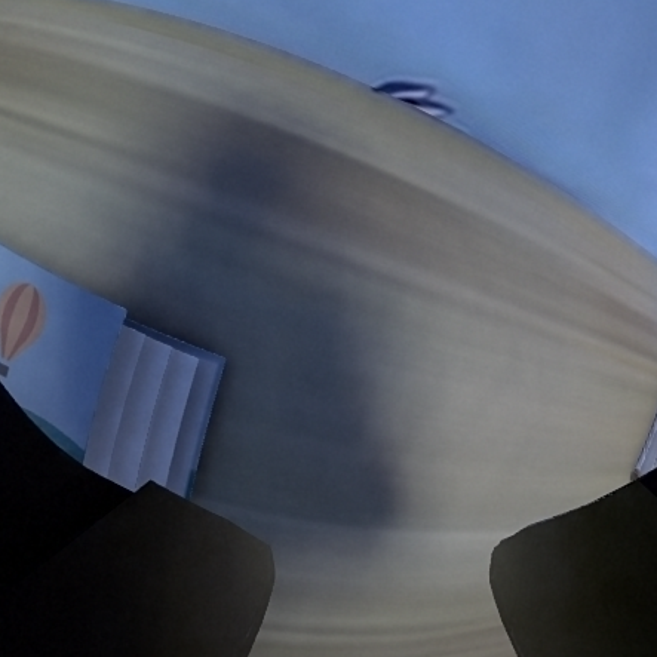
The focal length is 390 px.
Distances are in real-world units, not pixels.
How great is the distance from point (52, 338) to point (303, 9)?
14.7 centimetres

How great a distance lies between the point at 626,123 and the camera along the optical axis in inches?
4.58

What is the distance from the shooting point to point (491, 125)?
0.158m

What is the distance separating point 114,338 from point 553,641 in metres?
0.107

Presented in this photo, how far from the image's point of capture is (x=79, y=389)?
0.082 metres

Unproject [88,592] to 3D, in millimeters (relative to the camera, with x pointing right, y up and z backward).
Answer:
(-22, -25, -26)

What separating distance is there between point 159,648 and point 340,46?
193 mm

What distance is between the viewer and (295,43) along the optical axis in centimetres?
14.2

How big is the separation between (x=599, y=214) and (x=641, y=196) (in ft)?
0.115

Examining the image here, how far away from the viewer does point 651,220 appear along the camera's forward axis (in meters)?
0.173

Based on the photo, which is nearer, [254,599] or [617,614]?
[617,614]

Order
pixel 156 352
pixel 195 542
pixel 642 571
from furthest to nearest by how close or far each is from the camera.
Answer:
pixel 156 352, pixel 195 542, pixel 642 571

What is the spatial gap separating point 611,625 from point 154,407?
0.108 m

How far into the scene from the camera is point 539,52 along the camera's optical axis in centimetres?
10.4

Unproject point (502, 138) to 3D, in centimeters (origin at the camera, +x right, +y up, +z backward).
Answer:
(8.6, 9.4, -16.4)

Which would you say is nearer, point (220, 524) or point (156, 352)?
point (220, 524)

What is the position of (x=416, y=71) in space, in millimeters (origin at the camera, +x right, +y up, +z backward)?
(36, 111, -140)

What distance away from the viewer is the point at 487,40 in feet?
0.360

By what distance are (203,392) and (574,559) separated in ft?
0.345

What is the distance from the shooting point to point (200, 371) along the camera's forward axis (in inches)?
4.59

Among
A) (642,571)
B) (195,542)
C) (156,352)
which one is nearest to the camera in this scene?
(642,571)

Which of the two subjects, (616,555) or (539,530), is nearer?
(616,555)

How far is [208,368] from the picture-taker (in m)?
0.118
